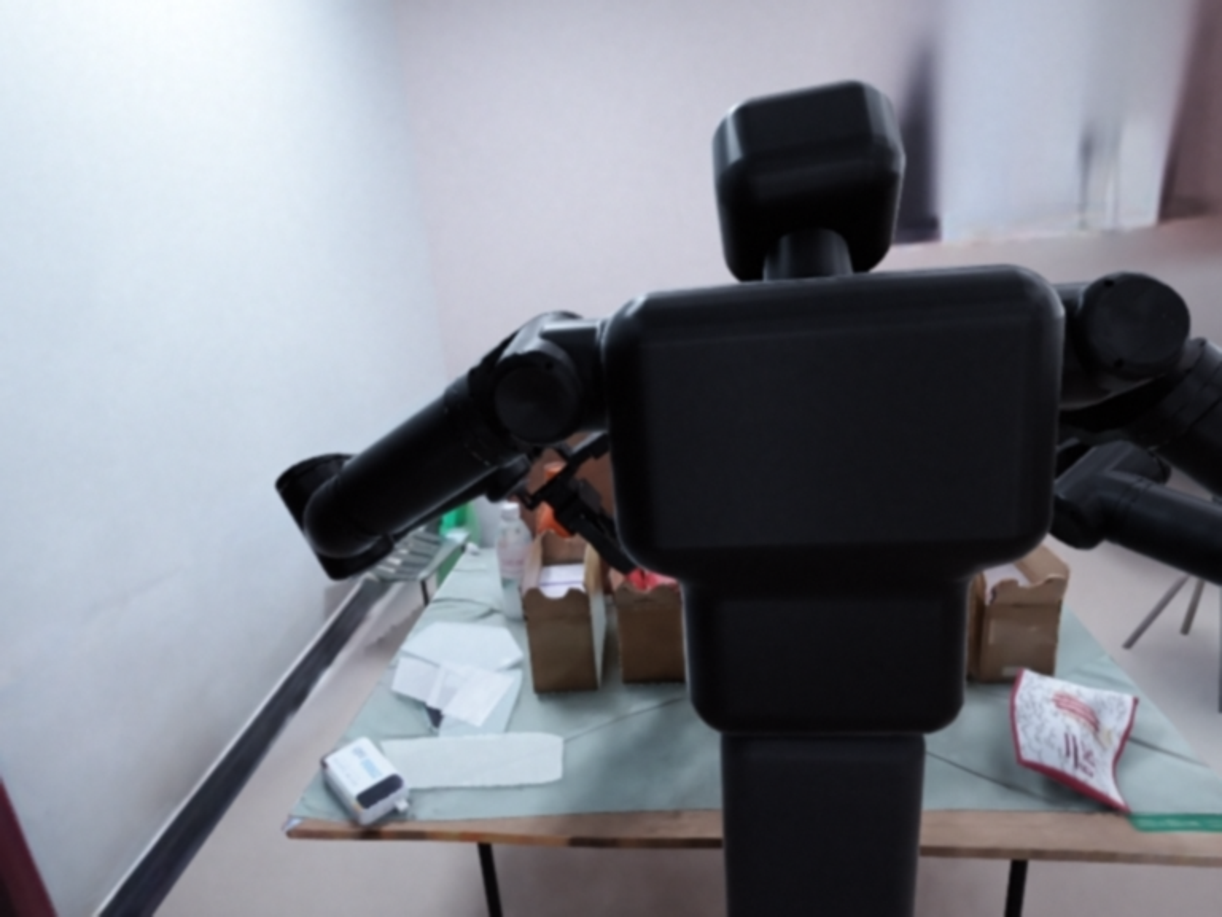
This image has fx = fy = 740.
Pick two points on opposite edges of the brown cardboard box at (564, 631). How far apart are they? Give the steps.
Physical span ≈ 29.2 cm
Edge pixels: (554, 531), (571, 692)
Span in pixels = sqrt((571 - 554)^2 + (692 - 531)^2) = 162 px
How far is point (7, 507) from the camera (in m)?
1.216
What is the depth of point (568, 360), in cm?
59.6
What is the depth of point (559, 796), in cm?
98.2
